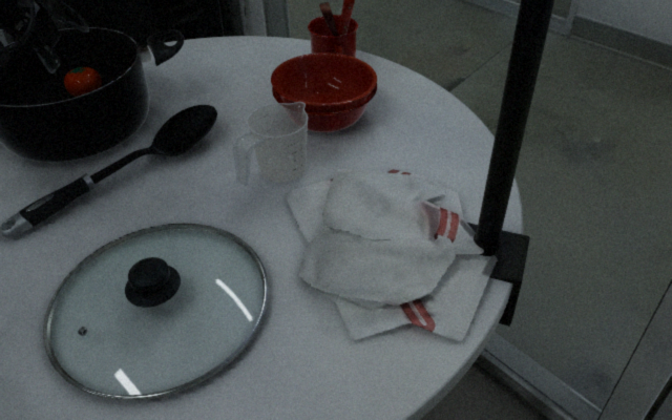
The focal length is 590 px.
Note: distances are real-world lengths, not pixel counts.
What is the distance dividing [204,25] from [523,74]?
3.374 feet

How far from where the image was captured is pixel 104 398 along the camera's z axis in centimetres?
58.6

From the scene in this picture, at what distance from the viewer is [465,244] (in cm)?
69.5

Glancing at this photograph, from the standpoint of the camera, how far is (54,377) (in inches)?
23.83

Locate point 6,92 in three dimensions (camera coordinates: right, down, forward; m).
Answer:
(-0.532, -0.189, 0.952)

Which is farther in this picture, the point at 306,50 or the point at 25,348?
the point at 306,50

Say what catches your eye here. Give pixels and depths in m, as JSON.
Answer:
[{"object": "red bowl", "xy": [343, 83], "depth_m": 0.964}, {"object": "glass pot lid", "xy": [173, 317], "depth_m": 0.619}, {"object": "white towel", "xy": [363, 222], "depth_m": 0.711}, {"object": "clear plastic cup", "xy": [288, 147], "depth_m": 0.777}, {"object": "black serving spoon", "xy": [175, 139], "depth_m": 0.900}]

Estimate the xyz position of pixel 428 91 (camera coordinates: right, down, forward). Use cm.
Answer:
(15.7, -20.0, 99.7)

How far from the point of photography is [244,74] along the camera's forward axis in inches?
41.72

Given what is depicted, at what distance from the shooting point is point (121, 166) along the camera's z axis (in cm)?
82.5

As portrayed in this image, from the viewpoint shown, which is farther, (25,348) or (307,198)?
(307,198)

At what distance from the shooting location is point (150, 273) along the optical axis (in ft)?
2.054

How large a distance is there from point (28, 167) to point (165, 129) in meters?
0.205

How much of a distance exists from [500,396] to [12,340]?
1.077 metres

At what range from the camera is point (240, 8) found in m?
1.470

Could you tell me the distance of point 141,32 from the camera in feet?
4.219

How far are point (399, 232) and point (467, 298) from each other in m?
0.109

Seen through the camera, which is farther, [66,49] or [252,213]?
[66,49]
